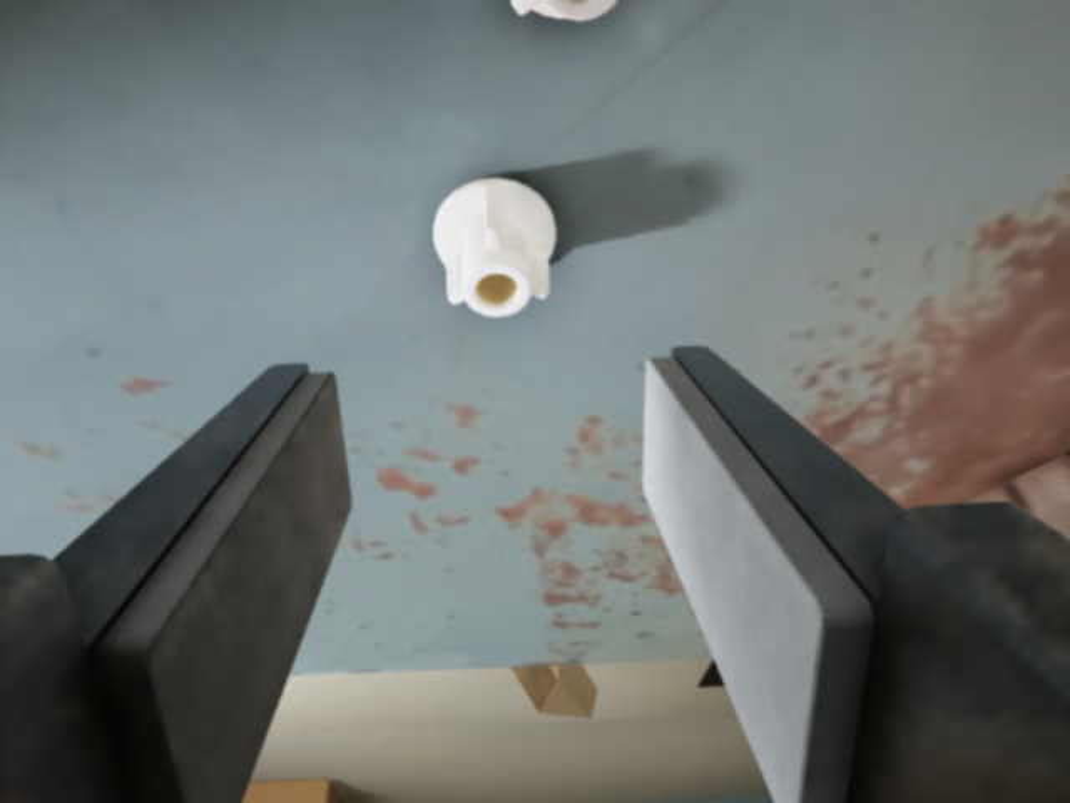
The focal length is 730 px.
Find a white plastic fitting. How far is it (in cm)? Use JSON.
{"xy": [489, 263], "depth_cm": 12.6}
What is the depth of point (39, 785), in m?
0.033
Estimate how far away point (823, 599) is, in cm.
4.0
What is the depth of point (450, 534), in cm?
22.5
